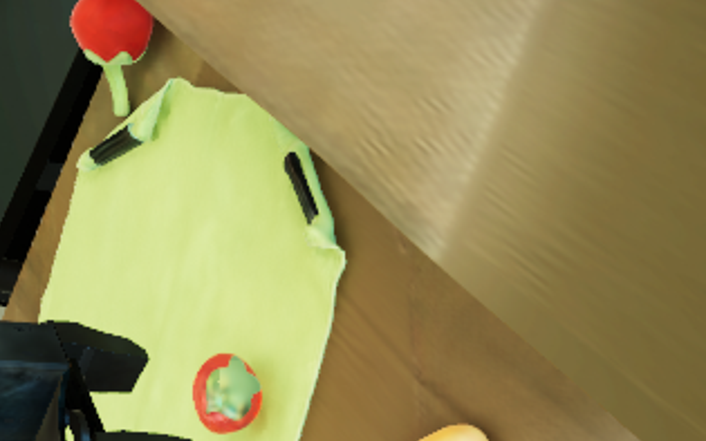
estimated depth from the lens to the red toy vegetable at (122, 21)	34.2 inches
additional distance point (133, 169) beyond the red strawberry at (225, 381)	6.4 inches
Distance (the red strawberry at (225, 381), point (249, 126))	6.3 inches
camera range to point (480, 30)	19.4 inches
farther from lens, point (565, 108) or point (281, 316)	Point (281, 316)
